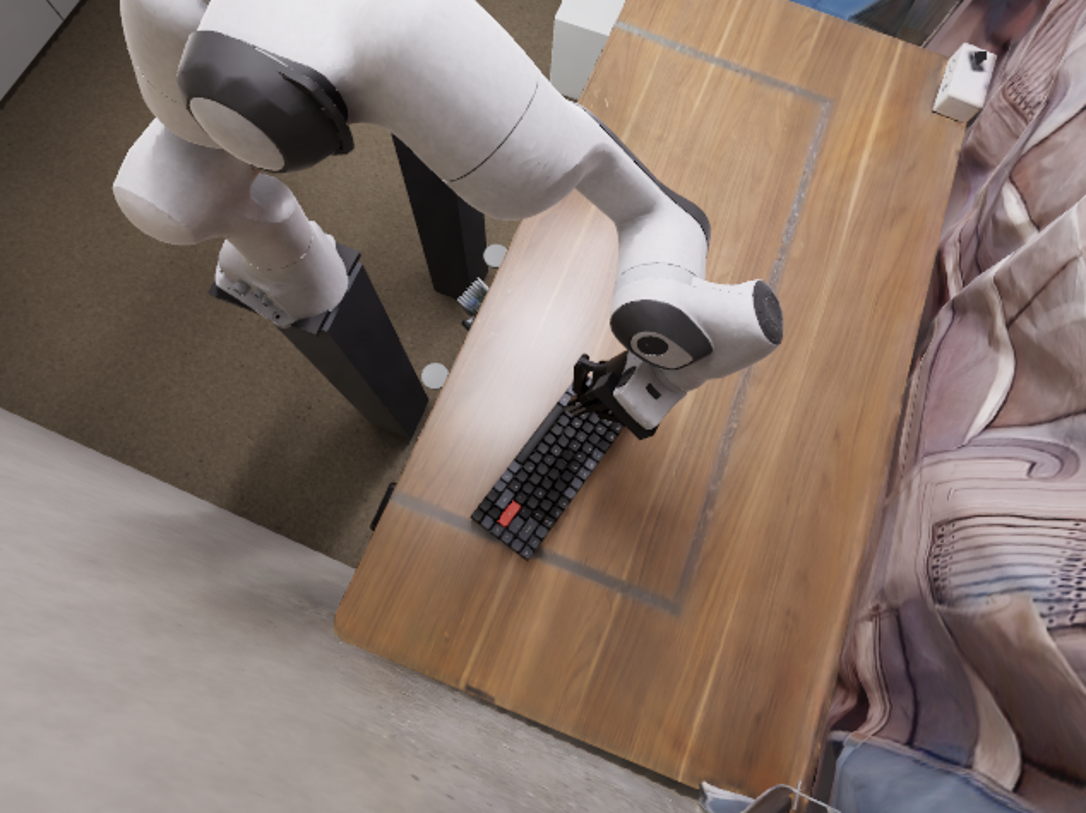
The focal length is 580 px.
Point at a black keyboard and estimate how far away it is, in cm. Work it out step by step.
Position in the image: (531, 490)
Opposite edges: (520, 451), (577, 493)
Size in pixels = √((577 - 520)² + (493 - 451)²) = 71 px
Actual size ≈ 11.2 cm
Depth = focal length × actual size / size in pixels = 580 × 11.2 / 71 = 91.5 cm
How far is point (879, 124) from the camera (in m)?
1.146
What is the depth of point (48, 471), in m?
1.151
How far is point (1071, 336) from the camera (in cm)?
65.3
